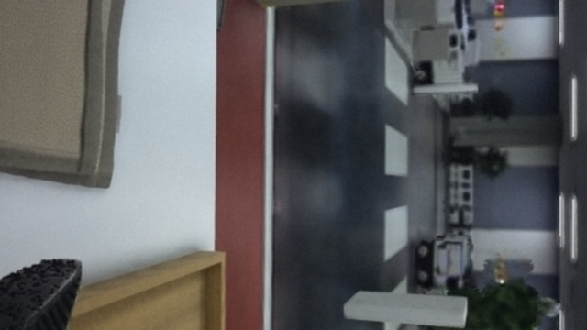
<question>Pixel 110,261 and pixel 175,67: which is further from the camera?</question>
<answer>Pixel 175,67.</answer>
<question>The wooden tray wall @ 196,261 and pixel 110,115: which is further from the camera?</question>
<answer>The wooden tray wall @ 196,261.</answer>
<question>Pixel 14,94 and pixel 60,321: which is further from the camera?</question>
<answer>Pixel 14,94.</answer>
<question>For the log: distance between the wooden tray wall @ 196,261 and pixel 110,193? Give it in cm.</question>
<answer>11 cm.</answer>
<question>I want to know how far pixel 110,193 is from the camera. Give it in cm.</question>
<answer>45 cm.</answer>
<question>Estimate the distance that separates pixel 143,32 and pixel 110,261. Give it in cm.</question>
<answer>18 cm.</answer>
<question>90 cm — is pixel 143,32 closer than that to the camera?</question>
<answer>Yes.</answer>
